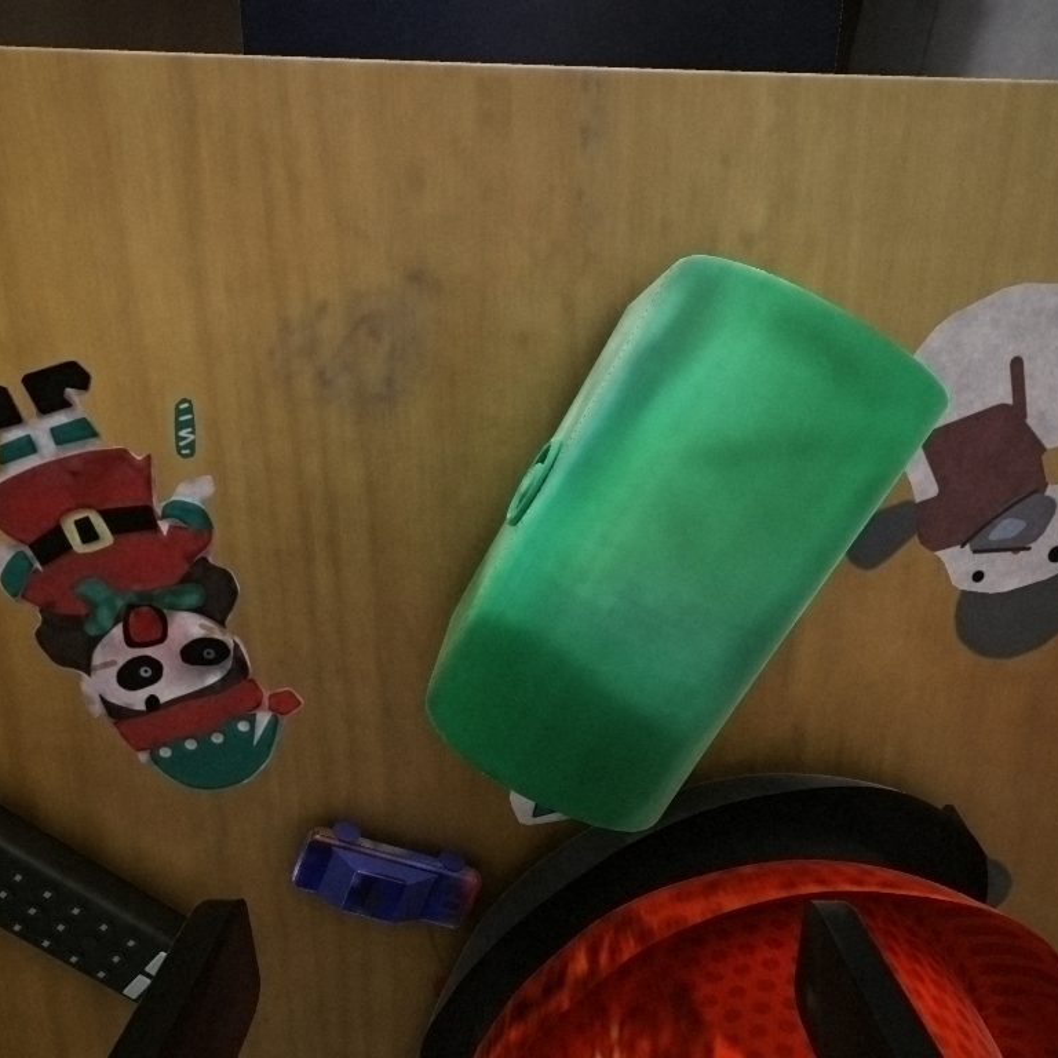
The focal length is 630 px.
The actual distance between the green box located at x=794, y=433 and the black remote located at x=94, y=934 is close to 11.8 in.
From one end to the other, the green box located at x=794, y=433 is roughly 5.3 in.
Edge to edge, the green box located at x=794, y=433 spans 3.1 in.
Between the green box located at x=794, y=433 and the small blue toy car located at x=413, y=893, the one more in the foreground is the green box.
